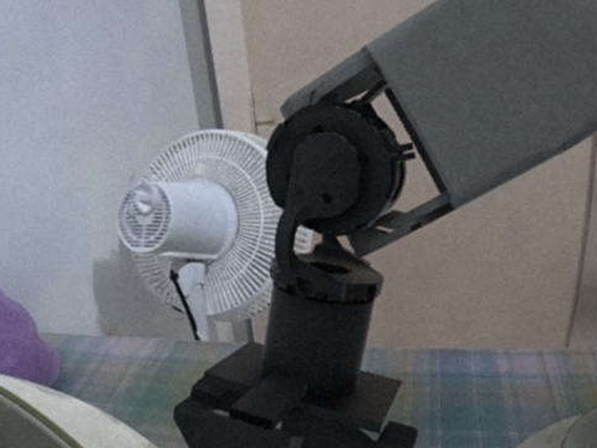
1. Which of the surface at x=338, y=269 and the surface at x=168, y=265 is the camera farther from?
The surface at x=168, y=265 is deeper.
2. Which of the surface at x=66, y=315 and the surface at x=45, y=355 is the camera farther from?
The surface at x=66, y=315 is deeper.
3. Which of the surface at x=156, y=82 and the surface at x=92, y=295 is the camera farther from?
The surface at x=156, y=82 is deeper.
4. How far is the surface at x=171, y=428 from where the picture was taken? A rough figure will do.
Estimated at 44 centimetres.
